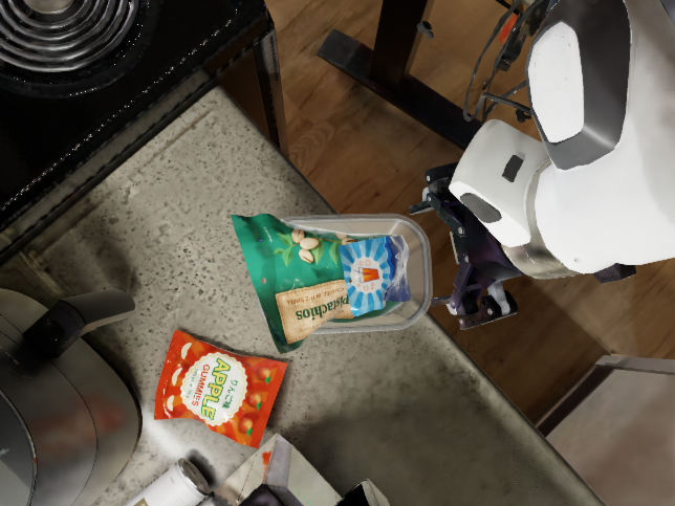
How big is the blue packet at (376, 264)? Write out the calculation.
Actual size ≈ 7.6 cm
Endpoints: (371, 239), (384, 305)
Size in the image = √((384 - 371)² + (305 - 239)²) = 67 px
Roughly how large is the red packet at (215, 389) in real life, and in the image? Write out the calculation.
Actual size ≈ 13.2 cm
Endpoints: (161, 373), (272, 407)
Size in the image = √((272 - 161)² + (407 - 373)²) = 116 px
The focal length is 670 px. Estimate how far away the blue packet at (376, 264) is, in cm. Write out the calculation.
Depth = focal length × actual size / size in the image = 670 × 7.6 / 67 = 76.0 cm
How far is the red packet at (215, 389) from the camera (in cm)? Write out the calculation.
Depth = focal length × actual size / size in the image = 670 × 13.2 / 116 = 76.2 cm
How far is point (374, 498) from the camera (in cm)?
65.9
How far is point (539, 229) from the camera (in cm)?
46.2
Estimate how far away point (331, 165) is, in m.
1.693
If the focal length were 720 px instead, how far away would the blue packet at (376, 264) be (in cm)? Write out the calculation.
Depth = focal length × actual size / size in the image = 720 × 7.6 / 67 = 81.7 cm
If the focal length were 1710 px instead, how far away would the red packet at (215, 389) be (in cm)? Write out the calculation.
Depth = focal length × actual size / size in the image = 1710 × 13.2 / 116 = 194.6 cm
